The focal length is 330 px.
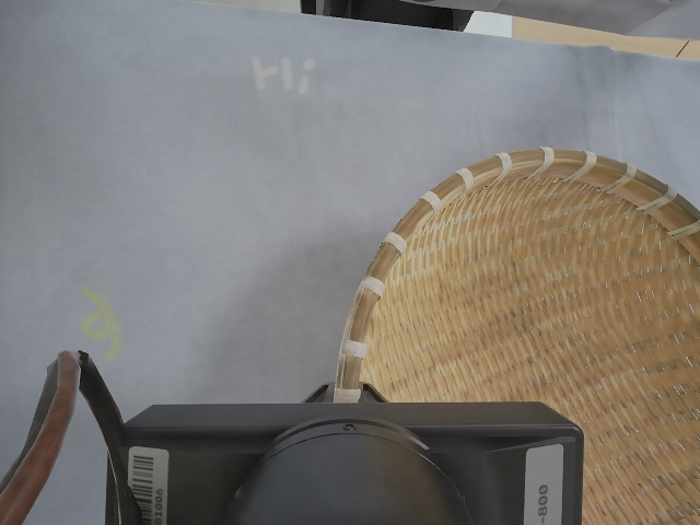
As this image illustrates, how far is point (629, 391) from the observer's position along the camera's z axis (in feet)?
0.78

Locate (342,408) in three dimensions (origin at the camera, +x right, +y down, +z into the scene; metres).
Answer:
(-0.002, 0.039, 0.087)

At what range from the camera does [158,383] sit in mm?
241

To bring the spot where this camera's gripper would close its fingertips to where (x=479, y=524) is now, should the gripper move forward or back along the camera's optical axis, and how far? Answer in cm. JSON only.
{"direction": "back", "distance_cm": 9.6}

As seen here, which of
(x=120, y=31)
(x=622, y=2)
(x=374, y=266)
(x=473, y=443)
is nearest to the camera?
(x=473, y=443)

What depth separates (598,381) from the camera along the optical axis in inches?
9.50

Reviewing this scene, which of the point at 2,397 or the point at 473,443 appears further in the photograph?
the point at 2,397

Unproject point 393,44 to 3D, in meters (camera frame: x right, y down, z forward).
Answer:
(0.040, -0.202, 0.301)

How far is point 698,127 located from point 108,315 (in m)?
0.63

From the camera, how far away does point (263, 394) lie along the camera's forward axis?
25.5 centimetres

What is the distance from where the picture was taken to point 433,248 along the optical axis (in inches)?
8.75

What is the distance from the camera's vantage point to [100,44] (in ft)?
0.83

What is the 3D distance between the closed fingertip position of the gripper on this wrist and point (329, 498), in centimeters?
12.6

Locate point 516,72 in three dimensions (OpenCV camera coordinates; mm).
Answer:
(168, -191, 327)

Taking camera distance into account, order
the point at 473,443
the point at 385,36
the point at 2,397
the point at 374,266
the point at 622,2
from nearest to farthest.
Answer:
the point at 473,443 → the point at 374,266 → the point at 2,397 → the point at 385,36 → the point at 622,2

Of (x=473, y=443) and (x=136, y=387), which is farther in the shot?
(x=136, y=387)

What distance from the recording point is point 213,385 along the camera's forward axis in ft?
0.81

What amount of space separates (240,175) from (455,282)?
190 millimetres

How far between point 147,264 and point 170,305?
0.118ft

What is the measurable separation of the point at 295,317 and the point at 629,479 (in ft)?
0.84

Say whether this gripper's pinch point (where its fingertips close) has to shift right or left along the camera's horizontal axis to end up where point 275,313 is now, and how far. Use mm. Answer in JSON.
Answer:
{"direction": "left", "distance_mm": 59}

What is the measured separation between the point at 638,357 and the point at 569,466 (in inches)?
9.06

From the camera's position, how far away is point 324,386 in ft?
0.53

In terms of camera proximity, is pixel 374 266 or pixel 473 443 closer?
pixel 473 443

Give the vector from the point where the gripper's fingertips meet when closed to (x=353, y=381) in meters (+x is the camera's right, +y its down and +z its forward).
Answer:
(0.003, -0.017, -0.032)

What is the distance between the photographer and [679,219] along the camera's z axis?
0.20 m

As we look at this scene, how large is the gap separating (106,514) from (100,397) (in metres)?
0.03
